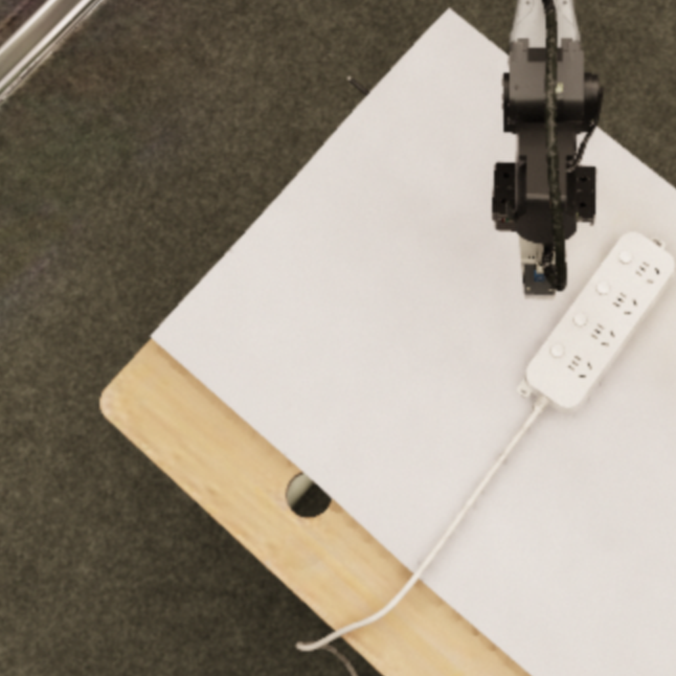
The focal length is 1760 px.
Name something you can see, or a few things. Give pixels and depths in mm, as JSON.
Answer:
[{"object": "white power strip", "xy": [615, 309], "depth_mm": 1869}]

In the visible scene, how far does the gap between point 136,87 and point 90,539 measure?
2.273 ft

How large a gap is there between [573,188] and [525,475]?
0.397 meters

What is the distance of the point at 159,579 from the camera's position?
2565 millimetres

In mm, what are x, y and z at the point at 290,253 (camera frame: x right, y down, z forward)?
(-53, -94, 1952)

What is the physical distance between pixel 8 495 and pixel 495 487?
98.4cm

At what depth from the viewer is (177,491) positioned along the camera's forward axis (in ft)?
8.490

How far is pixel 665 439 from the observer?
6.125 ft

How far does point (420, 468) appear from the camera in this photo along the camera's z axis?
6.197ft

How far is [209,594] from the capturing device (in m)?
2.553

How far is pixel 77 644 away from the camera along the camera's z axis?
2.560m

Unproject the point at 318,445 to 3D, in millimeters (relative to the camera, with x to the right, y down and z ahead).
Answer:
(-20, 115, 1906)

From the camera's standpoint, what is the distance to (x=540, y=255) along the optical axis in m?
1.665

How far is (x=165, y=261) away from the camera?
2658 millimetres
